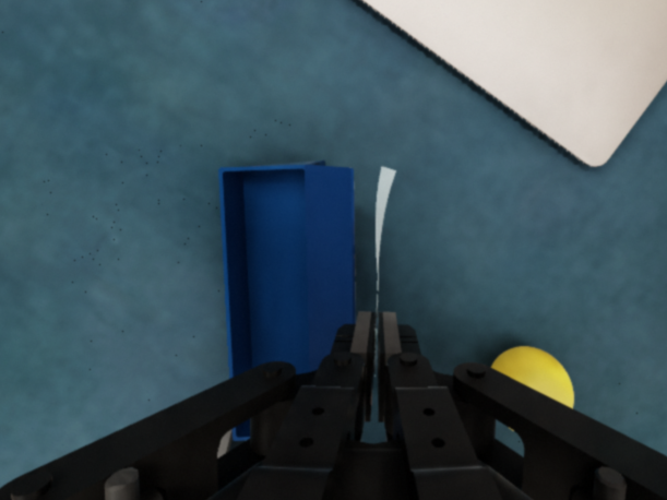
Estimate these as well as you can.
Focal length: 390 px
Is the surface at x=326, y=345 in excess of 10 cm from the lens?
Yep.

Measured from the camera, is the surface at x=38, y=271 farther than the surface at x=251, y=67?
Yep.

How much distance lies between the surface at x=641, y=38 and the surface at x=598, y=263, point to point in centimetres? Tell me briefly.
Roughly 14.4 cm.

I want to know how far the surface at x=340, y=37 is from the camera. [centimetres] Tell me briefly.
Around 23.1 cm.

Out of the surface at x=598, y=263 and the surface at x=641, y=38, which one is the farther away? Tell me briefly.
The surface at x=598, y=263, I'd say.

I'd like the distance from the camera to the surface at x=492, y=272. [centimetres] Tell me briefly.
Approximately 25.0 cm.

